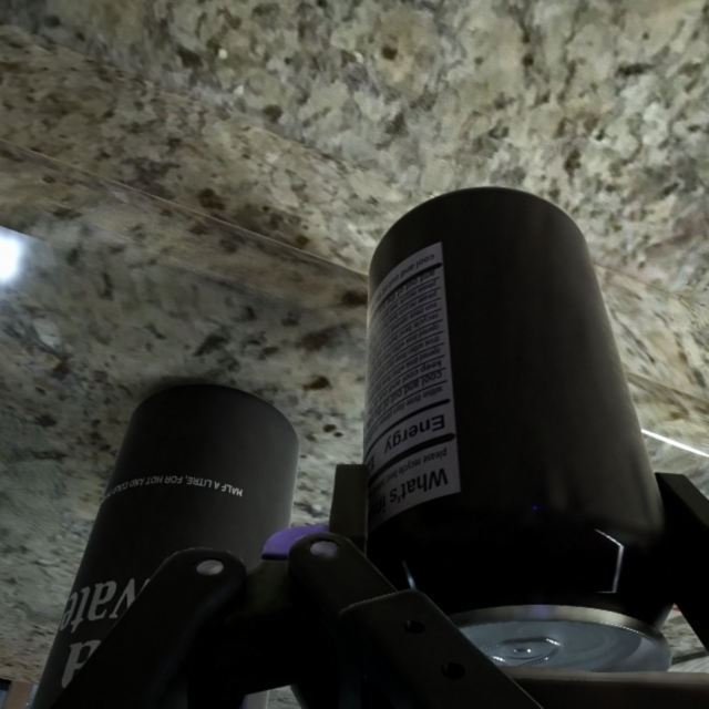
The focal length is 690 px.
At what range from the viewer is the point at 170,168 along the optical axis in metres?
0.27

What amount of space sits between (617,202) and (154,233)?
8.81 inches

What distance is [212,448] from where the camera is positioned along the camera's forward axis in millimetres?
248

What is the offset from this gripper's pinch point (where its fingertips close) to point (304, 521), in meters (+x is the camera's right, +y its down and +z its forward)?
(-0.060, 0.049, 0.181)

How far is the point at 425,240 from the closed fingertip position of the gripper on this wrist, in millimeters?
67

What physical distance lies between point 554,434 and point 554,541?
2.1 cm

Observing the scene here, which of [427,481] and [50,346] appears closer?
[427,481]

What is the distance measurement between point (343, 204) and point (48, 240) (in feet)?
0.42

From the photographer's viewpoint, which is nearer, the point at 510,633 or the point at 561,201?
the point at 510,633

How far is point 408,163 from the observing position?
1.077ft

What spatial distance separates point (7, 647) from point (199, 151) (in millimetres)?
416

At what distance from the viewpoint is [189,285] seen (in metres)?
0.23

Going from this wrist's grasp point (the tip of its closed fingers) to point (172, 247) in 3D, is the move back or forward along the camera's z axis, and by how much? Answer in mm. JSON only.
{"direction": "forward", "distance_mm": 67}

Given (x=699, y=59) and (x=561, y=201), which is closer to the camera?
(x=699, y=59)

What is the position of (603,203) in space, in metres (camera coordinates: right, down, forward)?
(0.122, -0.074, 0.339)

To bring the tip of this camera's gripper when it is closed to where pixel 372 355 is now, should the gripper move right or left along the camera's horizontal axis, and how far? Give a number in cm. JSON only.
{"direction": "left", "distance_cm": 3.0}

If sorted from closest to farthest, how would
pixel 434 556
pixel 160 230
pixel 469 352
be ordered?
1. pixel 434 556
2. pixel 469 352
3. pixel 160 230

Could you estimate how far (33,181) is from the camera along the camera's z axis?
227mm

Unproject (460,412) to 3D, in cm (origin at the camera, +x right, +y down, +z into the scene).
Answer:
(2.1, 1.2, 14.0)

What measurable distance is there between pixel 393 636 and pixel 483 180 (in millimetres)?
279

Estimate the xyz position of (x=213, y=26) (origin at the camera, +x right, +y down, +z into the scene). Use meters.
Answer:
(-0.058, -0.135, 0.286)

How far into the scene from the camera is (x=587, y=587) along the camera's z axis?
0.396 feet

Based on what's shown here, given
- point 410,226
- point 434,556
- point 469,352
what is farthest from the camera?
point 410,226

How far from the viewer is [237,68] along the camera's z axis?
29.9 centimetres

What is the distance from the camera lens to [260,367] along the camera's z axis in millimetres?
264

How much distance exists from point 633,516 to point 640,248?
0.867ft

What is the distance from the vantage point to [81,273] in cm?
23.3
